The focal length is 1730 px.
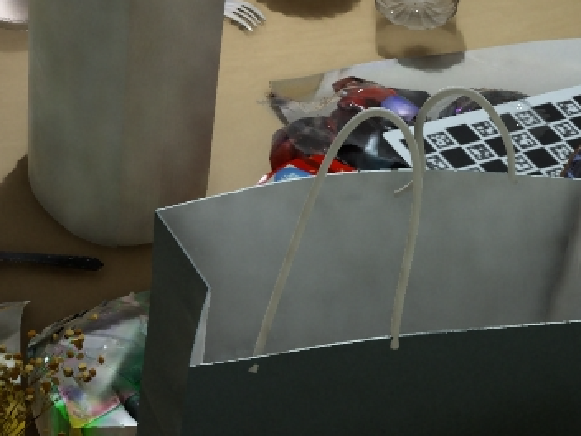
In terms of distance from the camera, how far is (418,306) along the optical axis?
2.881 feet

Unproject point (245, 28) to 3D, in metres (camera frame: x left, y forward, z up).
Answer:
(0.035, 1.343, 0.146)

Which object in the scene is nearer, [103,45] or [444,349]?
[444,349]

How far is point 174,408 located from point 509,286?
0.590ft

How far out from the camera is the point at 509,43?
1.368m

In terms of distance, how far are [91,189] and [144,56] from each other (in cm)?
11.3

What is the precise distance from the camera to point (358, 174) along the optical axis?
814 mm

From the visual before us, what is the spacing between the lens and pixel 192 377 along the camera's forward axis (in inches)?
28.45

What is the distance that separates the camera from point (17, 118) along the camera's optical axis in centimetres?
123.3

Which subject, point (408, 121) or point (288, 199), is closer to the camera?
point (288, 199)

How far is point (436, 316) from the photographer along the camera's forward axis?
88.5 centimetres

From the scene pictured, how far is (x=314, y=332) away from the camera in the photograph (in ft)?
2.891

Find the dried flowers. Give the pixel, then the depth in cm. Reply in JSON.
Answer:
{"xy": [14, 374], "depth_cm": 75.6}

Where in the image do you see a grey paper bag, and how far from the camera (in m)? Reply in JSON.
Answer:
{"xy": [339, 370], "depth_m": 0.741}

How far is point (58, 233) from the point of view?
1.150 meters

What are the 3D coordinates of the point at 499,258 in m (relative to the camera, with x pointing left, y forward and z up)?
(-0.104, 0.861, -0.020)

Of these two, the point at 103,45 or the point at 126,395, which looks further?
the point at 103,45

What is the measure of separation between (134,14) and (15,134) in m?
0.230

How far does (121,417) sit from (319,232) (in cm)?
19.8
